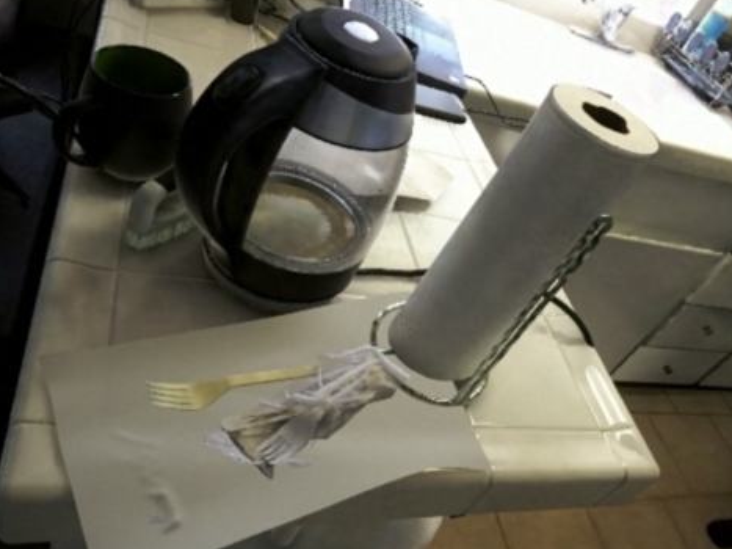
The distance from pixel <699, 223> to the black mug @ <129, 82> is 144 cm.
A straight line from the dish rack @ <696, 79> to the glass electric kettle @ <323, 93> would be 175 cm long.
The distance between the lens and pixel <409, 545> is 81 cm.
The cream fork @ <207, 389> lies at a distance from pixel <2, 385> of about 62 cm.
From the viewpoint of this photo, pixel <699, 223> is 157 cm away.
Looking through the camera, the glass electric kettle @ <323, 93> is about 45 cm away.
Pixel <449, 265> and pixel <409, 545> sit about 46 cm from each other.
